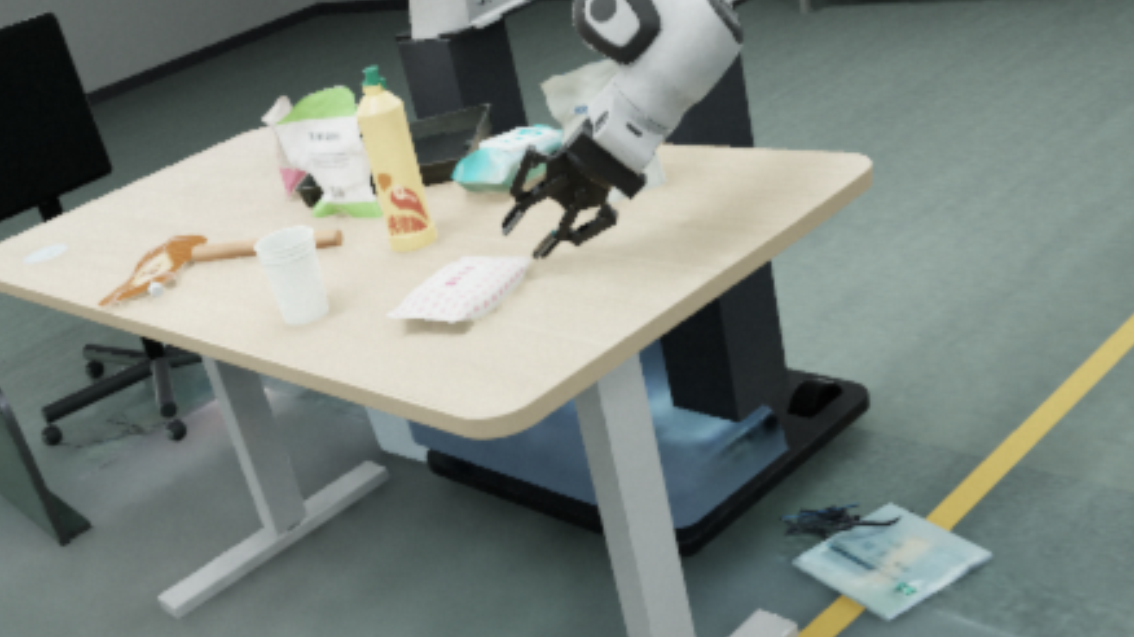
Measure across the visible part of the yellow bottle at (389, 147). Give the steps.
Real size: about 21.9 cm
Edges: (373, 85), (416, 251)
Size in the image = sqrt((416 - 373)^2 + (251 - 85)^2) = 171 px
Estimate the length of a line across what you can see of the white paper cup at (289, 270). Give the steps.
Real size: about 11.9 cm
Edges: (281, 230), (300, 323)
Size in the image = sqrt((300 - 281)^2 + (323 - 230)^2) = 95 px
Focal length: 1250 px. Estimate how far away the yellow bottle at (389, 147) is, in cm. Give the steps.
Depth = focal length * real size / size in the image = 1250 * 21.9 / 171 = 160.1 cm
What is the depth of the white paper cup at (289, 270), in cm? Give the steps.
Depth = focal length * real size / size in the image = 1250 * 11.9 / 95 = 156.6 cm
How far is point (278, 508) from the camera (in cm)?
249.3
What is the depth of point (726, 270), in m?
1.35
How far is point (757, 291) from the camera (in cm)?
203.3
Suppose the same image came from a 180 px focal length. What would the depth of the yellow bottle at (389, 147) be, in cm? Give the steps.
Depth = focal length * real size / size in the image = 180 * 21.9 / 171 = 23.1 cm
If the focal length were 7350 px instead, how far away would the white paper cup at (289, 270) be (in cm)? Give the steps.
Depth = focal length * real size / size in the image = 7350 * 11.9 / 95 = 920.7 cm
